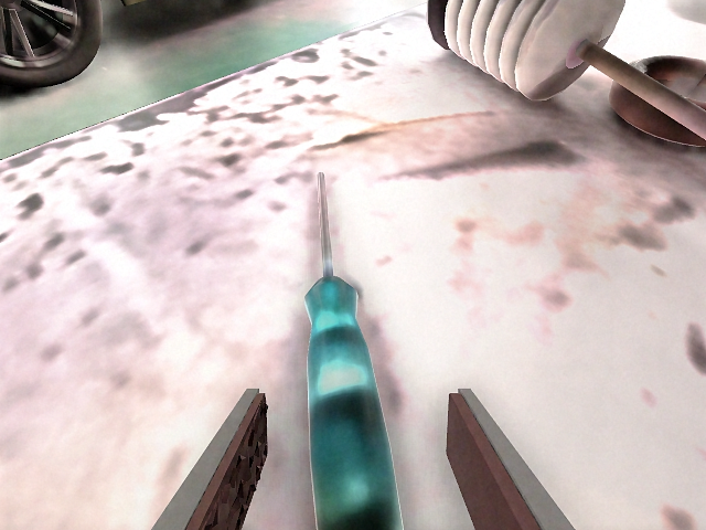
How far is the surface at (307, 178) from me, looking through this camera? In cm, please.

The camera sees the surface at (307, 178) at a depth of 18.8 cm.

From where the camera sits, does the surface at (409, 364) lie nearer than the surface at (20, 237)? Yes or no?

yes

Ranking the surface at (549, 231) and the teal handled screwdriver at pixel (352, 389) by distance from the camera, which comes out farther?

Comparing the teal handled screwdriver at pixel (352, 389) and the surface at (549, 231), the more distant object is the surface at (549, 231).

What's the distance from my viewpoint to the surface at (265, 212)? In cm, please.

From the viewpoint of this photo, the surface at (265, 212) is 17.1 cm away.

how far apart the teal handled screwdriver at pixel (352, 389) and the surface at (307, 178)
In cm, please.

The direct distance between the teal handled screwdriver at pixel (352, 389) and the surface at (307, 178) works out to 12.7 cm.

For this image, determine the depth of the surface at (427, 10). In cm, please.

Seen from the camera, the surface at (427, 10) lies at a depth of 26.6 cm.

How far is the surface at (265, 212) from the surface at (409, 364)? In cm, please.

As the crow flies, the surface at (265, 212) to the surface at (409, 364) is 10.2 cm.

